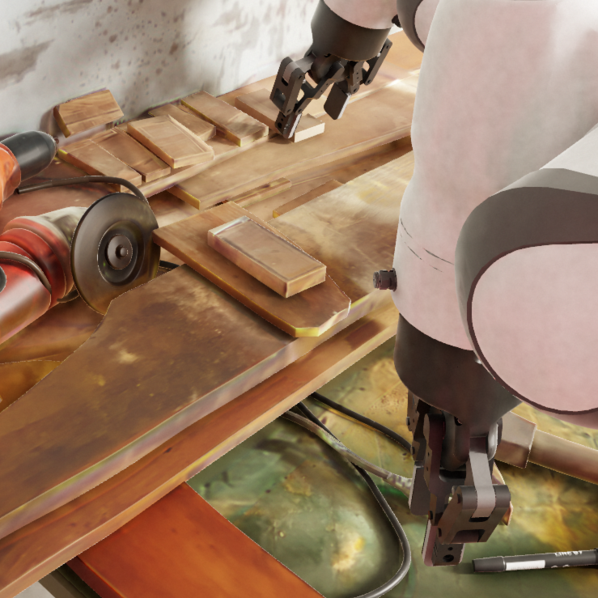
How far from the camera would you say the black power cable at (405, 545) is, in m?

I'd estimate 0.944m.

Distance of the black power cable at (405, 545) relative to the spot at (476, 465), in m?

Estimated: 0.329m.

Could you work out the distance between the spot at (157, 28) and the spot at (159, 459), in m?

That's roughly 0.516m.

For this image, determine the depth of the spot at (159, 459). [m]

0.926m or so.

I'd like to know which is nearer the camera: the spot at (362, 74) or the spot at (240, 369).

The spot at (240, 369), by the look of it.

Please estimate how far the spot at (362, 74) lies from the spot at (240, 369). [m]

My estimate is 0.420m.

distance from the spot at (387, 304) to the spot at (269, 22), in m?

It's about 0.432m.

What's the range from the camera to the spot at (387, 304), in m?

Somewhere near 1.112m.

